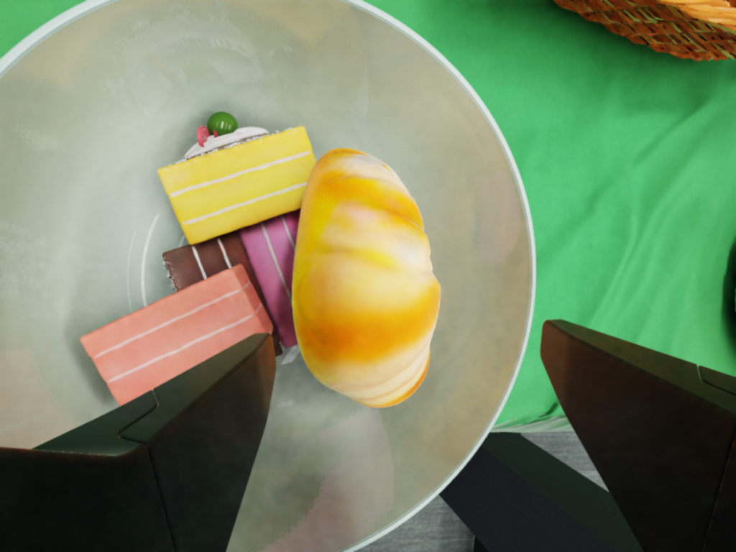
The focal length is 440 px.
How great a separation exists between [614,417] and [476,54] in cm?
25.0

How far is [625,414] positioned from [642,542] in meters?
0.02

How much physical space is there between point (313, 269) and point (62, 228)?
10.7 cm

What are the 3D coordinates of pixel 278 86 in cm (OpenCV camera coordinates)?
(-3.9, -8.2, 18.8)

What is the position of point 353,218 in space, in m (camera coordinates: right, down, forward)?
(-0.004, -0.018, 0.139)

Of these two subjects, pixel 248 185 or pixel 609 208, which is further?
pixel 609 208

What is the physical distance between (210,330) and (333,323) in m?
0.06

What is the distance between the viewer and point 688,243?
0.35 m

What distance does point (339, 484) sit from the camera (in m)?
0.19

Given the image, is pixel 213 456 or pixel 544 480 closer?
pixel 213 456

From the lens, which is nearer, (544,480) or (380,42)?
(380,42)

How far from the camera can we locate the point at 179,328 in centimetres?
16.9

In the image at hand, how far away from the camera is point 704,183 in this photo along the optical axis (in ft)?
1.14

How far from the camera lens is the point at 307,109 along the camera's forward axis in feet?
0.66

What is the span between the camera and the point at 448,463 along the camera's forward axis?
0.18 m

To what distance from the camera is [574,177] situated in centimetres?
30.4

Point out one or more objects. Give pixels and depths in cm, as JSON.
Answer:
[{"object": "yellow cake", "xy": [240, 160], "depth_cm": 18.2}, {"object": "yellow orange bread", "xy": [383, 350], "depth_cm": 14.0}]

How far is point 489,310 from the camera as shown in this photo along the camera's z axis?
0.20 metres
